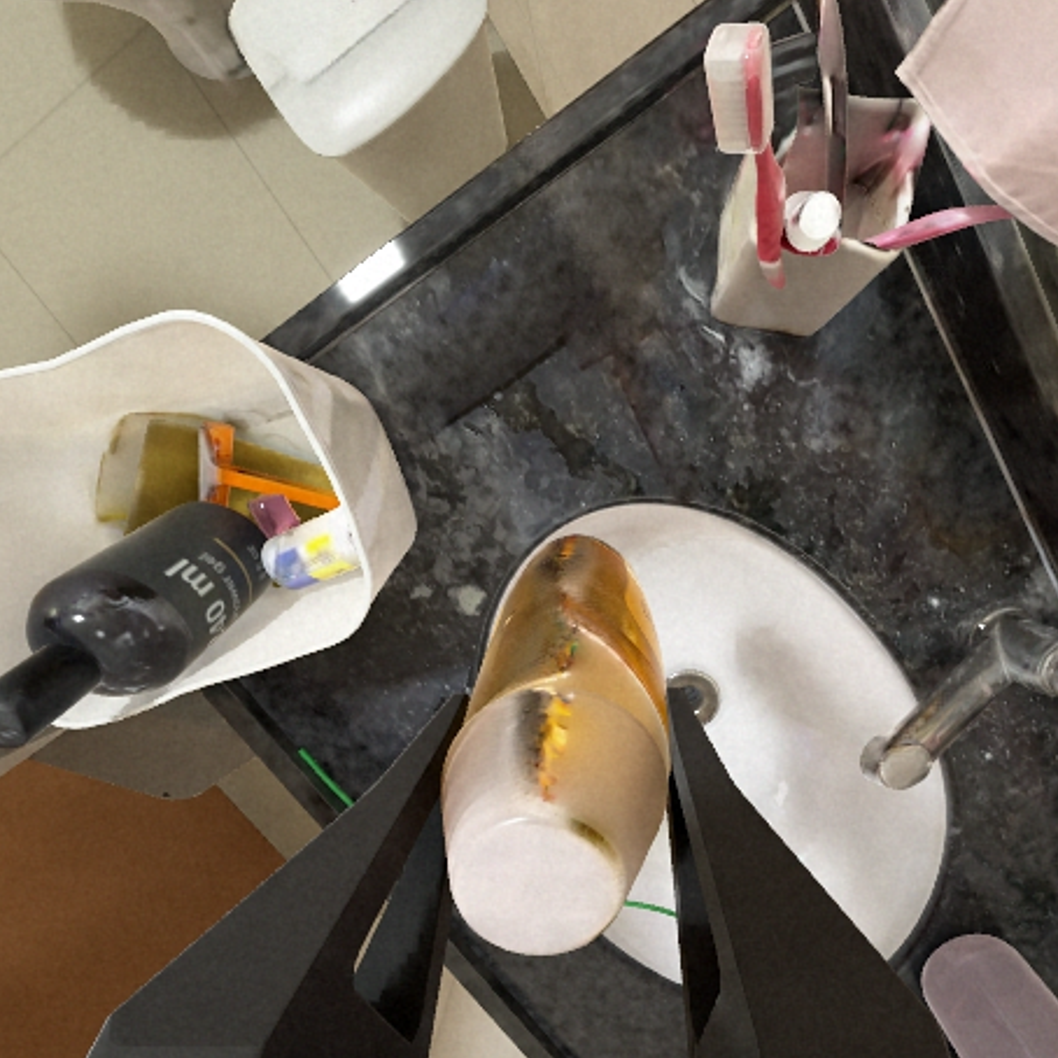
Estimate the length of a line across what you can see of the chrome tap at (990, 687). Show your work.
Actual size ≈ 12.2 cm
Endpoints: (897, 789), (1046, 627)
Apparent size = √((1046 − 897)² + (789 − 627)²) = 220 px
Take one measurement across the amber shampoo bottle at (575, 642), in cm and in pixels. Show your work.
Actual size ≈ 4.1 cm
Endpoints: (496, 621), (664, 667)
Apparent size = √((664 − 496)² + (667 − 621)²) = 174 px
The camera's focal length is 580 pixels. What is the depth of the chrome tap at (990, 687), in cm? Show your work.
Depth = focal length × actual size ÷ apparent size = 580 × 12.2 ÷ 220 = 32.2 cm
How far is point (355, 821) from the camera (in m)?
0.090
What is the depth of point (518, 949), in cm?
9.1
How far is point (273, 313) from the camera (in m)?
1.118
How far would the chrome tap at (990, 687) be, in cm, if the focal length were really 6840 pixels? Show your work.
Depth = focal length × actual size ÷ apparent size = 6840 × 12.2 ÷ 220 = 379.3 cm
